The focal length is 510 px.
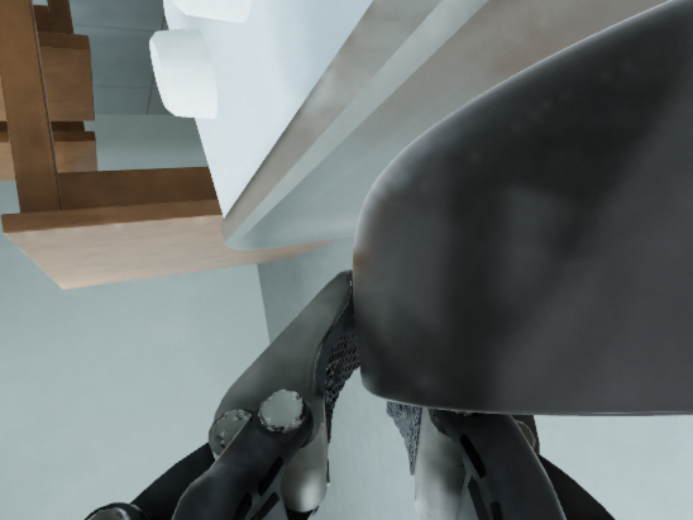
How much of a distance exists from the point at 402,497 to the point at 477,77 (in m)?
1.471

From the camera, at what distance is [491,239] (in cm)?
6.6

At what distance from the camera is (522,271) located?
0.203 feet

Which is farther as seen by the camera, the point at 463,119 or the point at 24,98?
the point at 24,98

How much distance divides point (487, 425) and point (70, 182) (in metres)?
0.793

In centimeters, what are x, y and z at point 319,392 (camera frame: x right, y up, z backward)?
(-0.5, -2.6, -9.8)

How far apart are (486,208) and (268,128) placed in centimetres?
11.2

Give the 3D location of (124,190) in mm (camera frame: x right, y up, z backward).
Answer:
(-325, 102, -769)

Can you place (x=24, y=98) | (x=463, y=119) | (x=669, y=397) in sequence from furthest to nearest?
(x=24, y=98)
(x=463, y=119)
(x=669, y=397)

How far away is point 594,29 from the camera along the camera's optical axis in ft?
0.309

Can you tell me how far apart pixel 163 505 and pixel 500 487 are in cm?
5.6

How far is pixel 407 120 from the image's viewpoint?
11.1 centimetres

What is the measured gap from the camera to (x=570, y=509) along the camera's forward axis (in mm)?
85

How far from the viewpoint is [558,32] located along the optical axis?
9.2 cm

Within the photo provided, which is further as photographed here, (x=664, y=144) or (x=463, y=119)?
(x=463, y=119)

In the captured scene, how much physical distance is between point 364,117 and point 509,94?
40 mm

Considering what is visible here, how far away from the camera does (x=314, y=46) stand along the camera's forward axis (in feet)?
0.388

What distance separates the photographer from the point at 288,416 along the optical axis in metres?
0.084

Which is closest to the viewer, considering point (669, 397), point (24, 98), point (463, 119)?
point (669, 397)

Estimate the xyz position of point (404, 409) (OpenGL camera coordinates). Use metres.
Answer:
(0.015, -0.037, -0.126)

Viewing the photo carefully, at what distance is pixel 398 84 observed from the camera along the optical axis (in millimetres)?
90

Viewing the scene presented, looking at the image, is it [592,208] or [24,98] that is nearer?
[592,208]

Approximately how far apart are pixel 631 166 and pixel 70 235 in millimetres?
835
